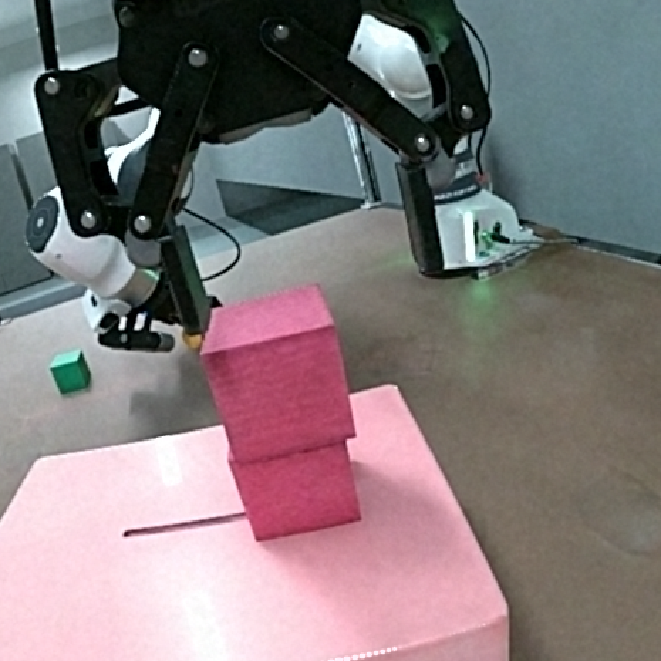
Operator: From the camera's point of view, is the pink cube at 245,361 or the point at 222,256 farther away?
a) the pink cube at 245,361 b) the point at 222,256
Robot: b
Operator: what's the gap in depth from the point at 242,17 to the point at 609,374
a) 0.37 metres b) 0.15 metres c) 0.24 metres
Robot: a
Operator: What depth does the camera see the point at 304,590 at?
a) 0.24 metres b) 0.36 metres c) 0.10 metres d) 0.15 metres
Robot: a
Operator: Camera distance of the point at 267,307?
a) 0.37 metres b) 0.18 metres c) 0.13 metres d) 0.26 metres
Robot: d
Operator: How far back from the lens is the point at 221,616?
a) 1.05 metres b) 0.10 metres c) 0.23 metres d) 0.49 metres
Robot: c
Operator: what is distance of the point at 644,326 to the camera
a) 1.58 metres b) 0.95 metres c) 0.57 metres
Robot: c
Operator: Q: distance between the point at 304,590 and the pink cube at 245,361?
a) 0.40 metres b) 0.73 metres c) 0.22 metres d) 0.12 metres
Robot: d
